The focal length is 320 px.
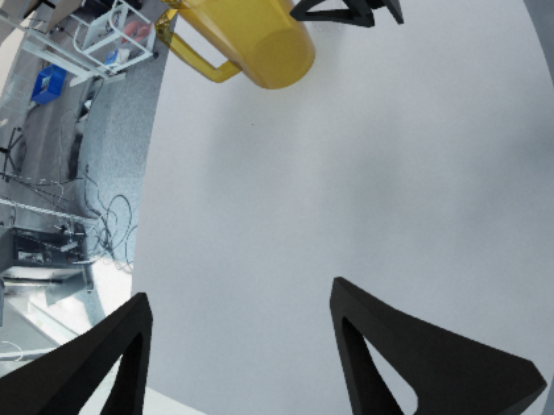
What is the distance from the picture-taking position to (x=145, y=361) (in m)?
0.094

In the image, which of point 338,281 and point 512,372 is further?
point 338,281

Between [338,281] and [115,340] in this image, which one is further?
[338,281]

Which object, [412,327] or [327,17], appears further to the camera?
[327,17]

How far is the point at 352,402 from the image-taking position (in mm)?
90

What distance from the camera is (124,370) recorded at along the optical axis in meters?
0.086

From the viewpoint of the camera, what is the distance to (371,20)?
24.5cm

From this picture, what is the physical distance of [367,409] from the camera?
3.24 inches

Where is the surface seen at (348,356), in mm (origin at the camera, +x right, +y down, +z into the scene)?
(24, 49, 95)

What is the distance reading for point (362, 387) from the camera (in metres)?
0.087

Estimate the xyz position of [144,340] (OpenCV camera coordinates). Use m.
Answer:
(-0.044, 0.047, 0.096)

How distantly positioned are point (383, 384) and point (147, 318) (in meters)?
0.083

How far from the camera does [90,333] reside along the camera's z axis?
0.224 feet

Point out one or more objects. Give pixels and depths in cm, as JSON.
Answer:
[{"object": "yellow water jug", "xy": [239, 4], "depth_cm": 31.3}]

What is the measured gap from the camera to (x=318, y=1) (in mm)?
237

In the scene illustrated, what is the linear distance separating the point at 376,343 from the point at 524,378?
0.041m

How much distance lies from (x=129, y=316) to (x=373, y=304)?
2.80 inches
